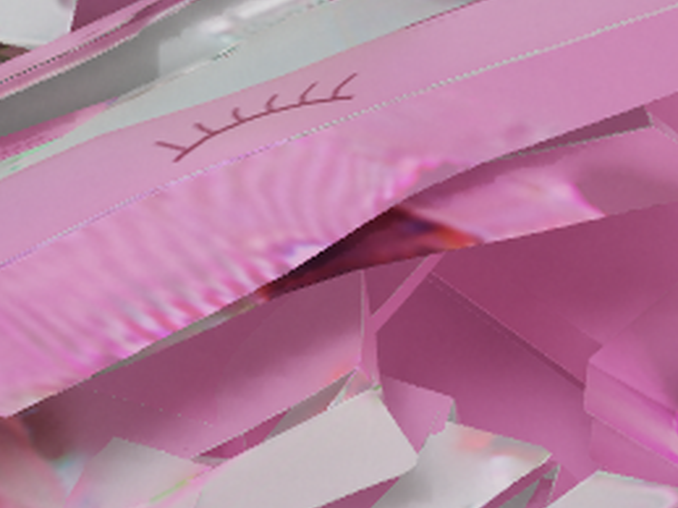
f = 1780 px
Measured from the camera, the surface at 629,420 sits behind the surface at 537,205 by 9.0 cm.
Looking through the camera, the surface at 352,202 is about 41.8 cm away.
When the surface at 634,37 and the surface at 184,58 are compared by camera distance, the farther is the surface at 184,58.
The straight-line distance between the surface at 537,205 and the surface at 634,37 is 4.7 cm.
